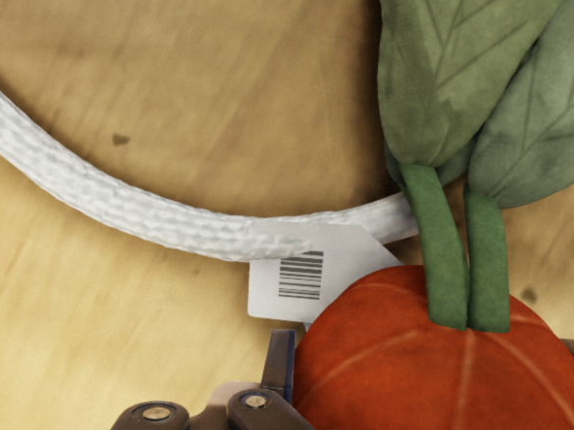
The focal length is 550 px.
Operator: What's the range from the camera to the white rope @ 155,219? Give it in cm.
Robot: 15.7 centimeters, roughly.
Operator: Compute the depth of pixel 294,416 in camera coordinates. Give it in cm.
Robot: I'd estimate 10.5 centimeters.
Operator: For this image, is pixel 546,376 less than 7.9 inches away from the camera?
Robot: Yes
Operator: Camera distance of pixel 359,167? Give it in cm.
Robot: Approximately 16.8 centimeters.
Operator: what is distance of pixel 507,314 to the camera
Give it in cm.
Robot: Estimated at 12.6 centimeters.
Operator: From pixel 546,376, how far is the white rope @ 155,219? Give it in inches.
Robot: 4.2 inches or so.
